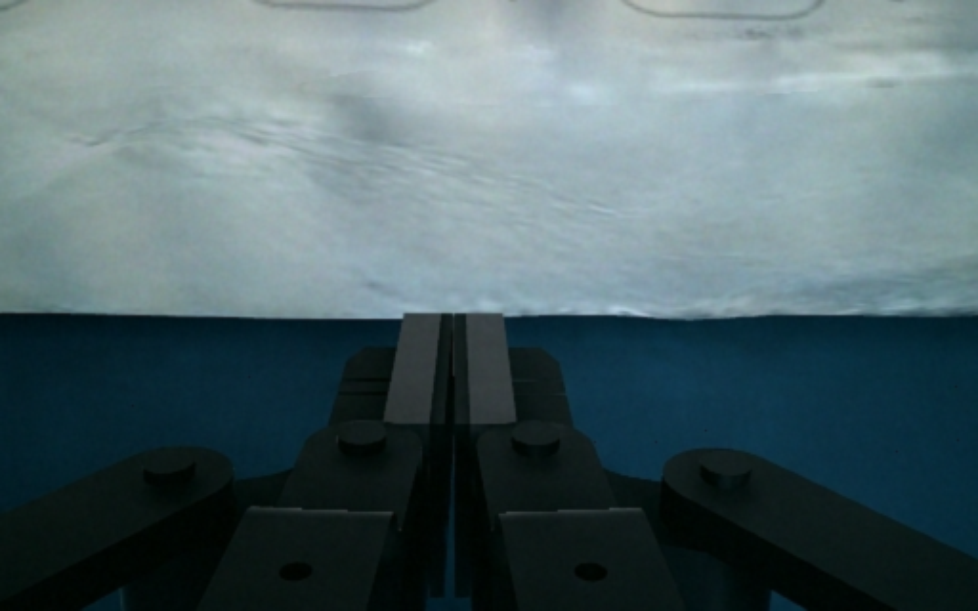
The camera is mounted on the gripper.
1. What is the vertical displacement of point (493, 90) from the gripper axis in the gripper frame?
3.7 centimetres up.
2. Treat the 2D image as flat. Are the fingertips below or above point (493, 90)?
Below.
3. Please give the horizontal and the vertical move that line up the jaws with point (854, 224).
6.8 centimetres to the right / 1.1 centimetres up.
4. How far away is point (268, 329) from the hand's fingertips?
About 9.4 centimetres.
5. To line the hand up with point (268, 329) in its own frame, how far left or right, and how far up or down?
3.9 centimetres to the left / 2.2 centimetres down.
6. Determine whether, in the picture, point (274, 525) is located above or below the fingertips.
Below.
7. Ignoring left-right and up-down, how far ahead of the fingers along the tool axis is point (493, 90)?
About 2.6 centimetres.
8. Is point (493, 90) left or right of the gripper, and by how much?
0.6 centimetres to the right.
